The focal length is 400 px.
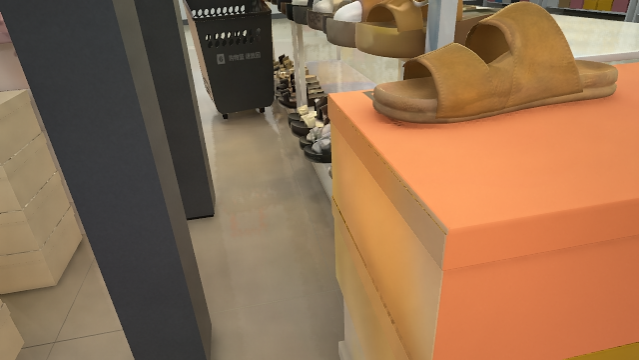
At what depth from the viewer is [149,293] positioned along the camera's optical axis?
2.035 ft

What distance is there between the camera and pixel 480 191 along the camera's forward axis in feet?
0.762

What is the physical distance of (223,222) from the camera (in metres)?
1.189

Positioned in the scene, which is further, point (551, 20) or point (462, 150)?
point (551, 20)

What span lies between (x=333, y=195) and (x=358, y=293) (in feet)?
0.402

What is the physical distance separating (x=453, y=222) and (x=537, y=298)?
90mm

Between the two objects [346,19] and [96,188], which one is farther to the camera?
[346,19]

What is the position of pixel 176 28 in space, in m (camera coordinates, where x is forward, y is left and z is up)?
(0.966, 0.349, 0.369)

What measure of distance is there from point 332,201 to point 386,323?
0.644 feet

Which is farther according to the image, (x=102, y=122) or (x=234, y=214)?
(x=234, y=214)

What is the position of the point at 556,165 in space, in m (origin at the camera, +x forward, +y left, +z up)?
(0.258, -0.154, 0.009)

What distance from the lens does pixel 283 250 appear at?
1.054m

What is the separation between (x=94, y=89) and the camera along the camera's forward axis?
475 mm

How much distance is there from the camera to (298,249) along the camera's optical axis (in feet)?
3.460

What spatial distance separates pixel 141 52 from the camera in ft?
1.776

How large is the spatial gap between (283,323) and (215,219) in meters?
0.480

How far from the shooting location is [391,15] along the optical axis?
1.935ft
